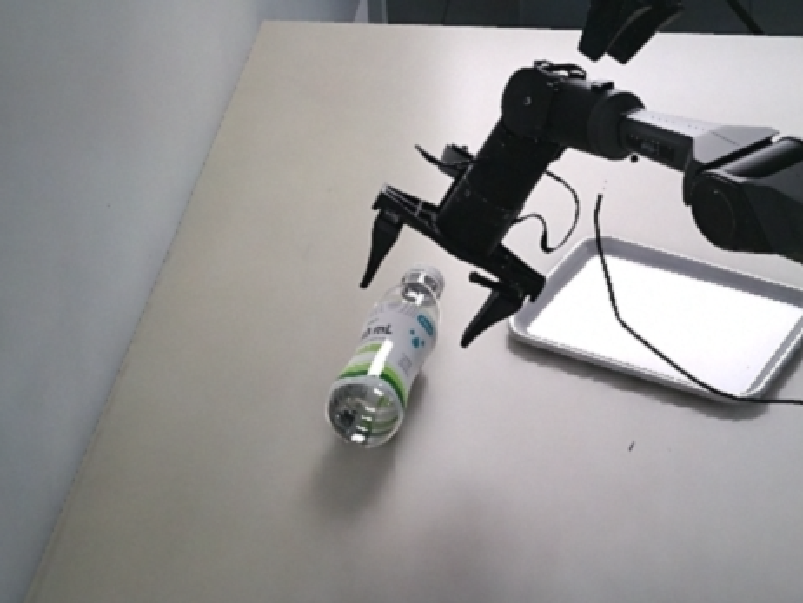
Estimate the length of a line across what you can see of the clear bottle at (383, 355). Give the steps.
Real size: about 6.2 cm
Endpoints: (358, 343), (418, 373)
Size in the image = sqrt((418 - 358)^2 + (373 - 343)^2) = 67 px
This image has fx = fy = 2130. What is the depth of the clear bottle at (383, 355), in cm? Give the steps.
Depth = focal length * real size / size in the image = 2130 * 6.2 / 67 = 197.1 cm
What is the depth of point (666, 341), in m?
2.008
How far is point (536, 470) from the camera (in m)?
1.865
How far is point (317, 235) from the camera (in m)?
2.191
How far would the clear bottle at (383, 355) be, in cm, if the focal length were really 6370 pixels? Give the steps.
Depth = focal length * real size / size in the image = 6370 * 6.2 / 67 = 589.5 cm
